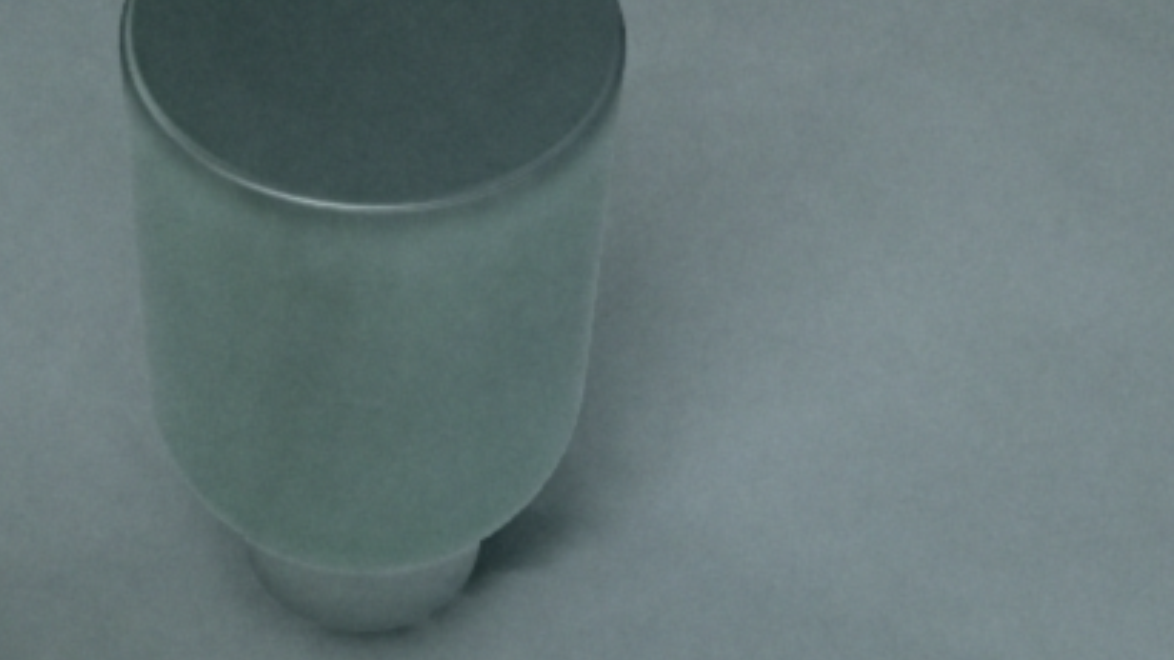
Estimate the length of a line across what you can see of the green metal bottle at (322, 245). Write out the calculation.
Actual span: about 6.8 cm
Edge pixels: (134, 245), (601, 245)
Span in the image = 601 - 134 = 467 px
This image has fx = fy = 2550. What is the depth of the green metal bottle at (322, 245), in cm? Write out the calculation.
Depth = focal length * actual span / span in the image = 2550 * 6.8 / 467 = 37.1 cm
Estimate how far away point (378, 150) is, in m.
0.34
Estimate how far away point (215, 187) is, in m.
0.34
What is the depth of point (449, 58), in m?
0.36
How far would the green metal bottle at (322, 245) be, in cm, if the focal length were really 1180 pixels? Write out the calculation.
Depth = focal length * actual span / span in the image = 1180 * 6.8 / 467 = 17.2 cm
